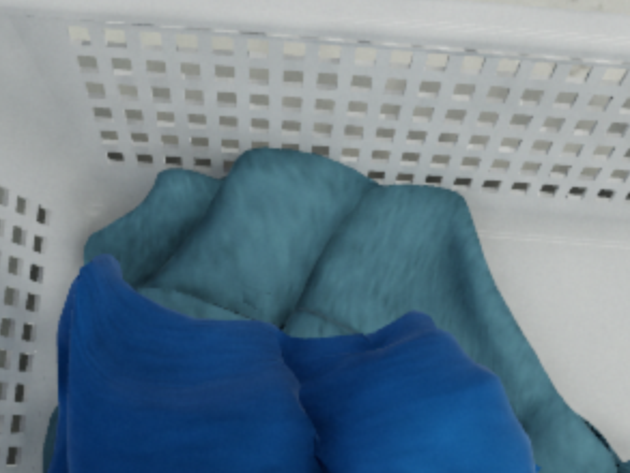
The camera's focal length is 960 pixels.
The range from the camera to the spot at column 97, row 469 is 121 mm.
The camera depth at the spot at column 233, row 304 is 327 mm.
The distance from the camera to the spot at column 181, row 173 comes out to 325 mm.
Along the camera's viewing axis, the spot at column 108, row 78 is 299 mm out.
